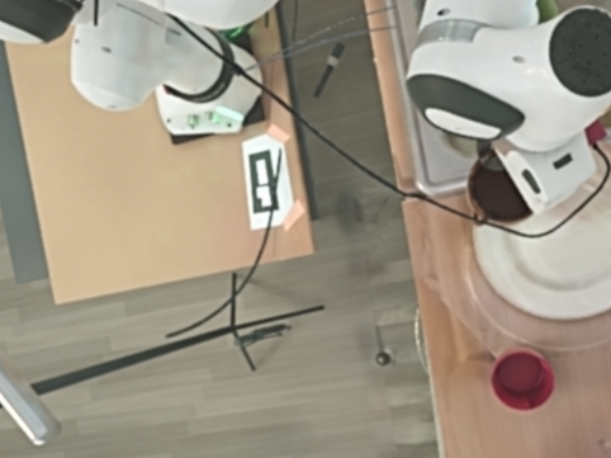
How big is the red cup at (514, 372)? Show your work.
True span: about 9.1 cm
Opposite edges: (498, 356), (545, 402)
Apparent span = sqrt((545 - 498)^2 + (402 - 356)^2) = 66 px
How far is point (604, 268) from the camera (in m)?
0.83
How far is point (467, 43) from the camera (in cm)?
45.9
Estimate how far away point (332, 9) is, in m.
1.80
